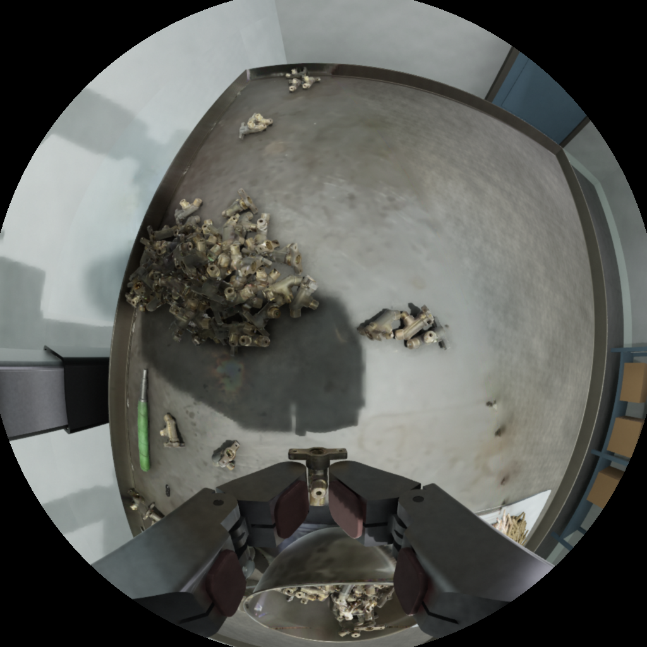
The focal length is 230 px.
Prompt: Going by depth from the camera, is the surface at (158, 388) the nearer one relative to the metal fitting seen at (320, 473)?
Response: no

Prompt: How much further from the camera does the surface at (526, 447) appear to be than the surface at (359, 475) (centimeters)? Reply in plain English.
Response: Looks like 9.9 centimeters.

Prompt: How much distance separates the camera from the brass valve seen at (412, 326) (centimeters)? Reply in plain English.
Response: Roughly 21.2 centimeters.

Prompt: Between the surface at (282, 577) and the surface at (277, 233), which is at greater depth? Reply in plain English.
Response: The surface at (277, 233) is farther.

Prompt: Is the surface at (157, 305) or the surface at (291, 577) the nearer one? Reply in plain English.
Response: The surface at (291, 577) is in front.

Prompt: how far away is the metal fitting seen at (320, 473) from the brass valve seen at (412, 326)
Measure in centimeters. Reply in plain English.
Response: ~15.4 centimeters

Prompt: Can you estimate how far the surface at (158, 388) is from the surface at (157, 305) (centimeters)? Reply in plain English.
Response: My estimate is 10.6 centimeters.

